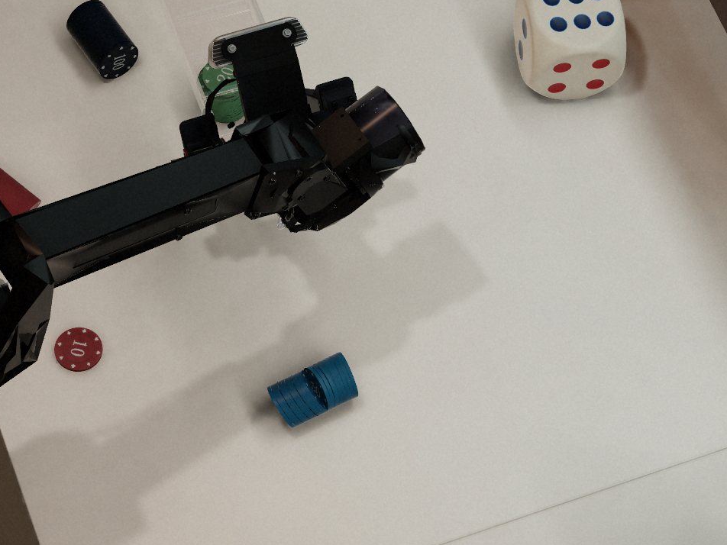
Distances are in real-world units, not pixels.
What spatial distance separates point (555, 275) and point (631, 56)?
22.9cm

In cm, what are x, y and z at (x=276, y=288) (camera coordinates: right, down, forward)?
(-7.2, 1.3, 216.2)

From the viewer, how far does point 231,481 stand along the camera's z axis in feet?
6.824

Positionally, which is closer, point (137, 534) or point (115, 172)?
point (137, 534)

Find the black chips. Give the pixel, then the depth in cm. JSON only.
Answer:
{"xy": [114, 52], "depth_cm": 222.4}

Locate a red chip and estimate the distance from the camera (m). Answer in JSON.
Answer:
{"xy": [82, 348], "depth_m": 2.126}

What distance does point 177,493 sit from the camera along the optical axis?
6.803 feet

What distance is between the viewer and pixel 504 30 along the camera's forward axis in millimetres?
2290

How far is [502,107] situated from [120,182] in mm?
505

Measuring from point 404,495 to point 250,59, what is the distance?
1.191 ft

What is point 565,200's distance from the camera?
221.2 centimetres

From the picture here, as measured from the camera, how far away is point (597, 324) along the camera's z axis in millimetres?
2158

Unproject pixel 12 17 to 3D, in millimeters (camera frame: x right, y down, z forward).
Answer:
(-302, -220, 2277)

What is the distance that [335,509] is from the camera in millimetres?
2072

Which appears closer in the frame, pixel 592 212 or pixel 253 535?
pixel 253 535

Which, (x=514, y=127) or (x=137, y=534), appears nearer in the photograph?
(x=137, y=534)

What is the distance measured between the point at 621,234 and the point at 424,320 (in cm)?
18.6

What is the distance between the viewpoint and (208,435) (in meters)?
2.098

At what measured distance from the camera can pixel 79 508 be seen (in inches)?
81.27
